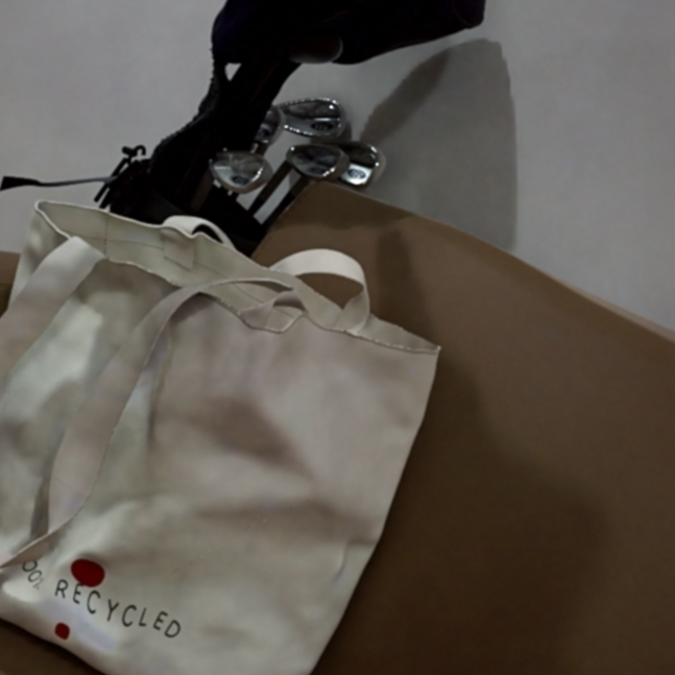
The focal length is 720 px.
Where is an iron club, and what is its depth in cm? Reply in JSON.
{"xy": [320, 169], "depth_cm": 78.4}
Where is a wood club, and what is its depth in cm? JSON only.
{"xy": [306, 44], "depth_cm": 67.6}
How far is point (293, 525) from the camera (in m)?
0.533
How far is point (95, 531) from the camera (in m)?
0.543
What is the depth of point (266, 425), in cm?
48.6
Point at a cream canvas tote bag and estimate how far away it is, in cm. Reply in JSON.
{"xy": [240, 388], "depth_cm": 47.2}
